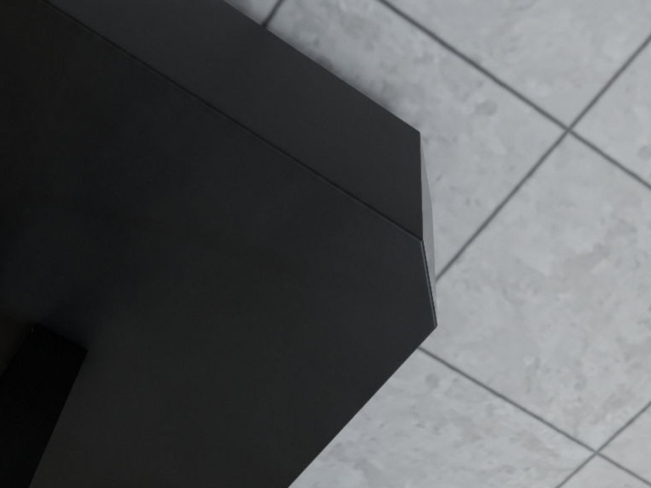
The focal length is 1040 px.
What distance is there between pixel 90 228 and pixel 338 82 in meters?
0.280

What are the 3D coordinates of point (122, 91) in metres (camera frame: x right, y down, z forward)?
(-0.153, -0.115, 0.790)

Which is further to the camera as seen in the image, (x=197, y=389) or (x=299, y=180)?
(x=197, y=389)

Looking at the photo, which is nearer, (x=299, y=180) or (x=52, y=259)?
(x=299, y=180)

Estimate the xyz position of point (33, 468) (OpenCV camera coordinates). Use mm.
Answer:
(-219, 169, 792)

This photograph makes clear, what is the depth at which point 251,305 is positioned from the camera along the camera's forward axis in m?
0.884

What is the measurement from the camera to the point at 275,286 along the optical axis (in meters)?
0.873

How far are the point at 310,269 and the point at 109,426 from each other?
25.8cm

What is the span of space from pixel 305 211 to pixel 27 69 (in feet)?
0.775

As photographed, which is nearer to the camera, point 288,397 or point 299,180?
point 299,180

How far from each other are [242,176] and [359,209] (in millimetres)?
97

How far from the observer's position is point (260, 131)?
31.89 inches

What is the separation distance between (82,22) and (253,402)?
1.203 ft

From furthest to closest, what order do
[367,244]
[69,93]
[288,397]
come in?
[288,397]
[367,244]
[69,93]

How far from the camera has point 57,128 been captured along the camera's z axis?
31.89 inches

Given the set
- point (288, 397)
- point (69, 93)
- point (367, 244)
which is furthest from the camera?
point (288, 397)

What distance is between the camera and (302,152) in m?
0.826

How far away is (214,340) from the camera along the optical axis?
35.65 inches

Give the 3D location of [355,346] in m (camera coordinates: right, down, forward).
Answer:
(0.026, 0.088, 0.899)

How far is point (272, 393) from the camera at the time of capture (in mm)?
932

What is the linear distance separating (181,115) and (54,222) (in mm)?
148

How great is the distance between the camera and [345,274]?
0.862 meters

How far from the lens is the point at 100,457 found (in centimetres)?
98.5
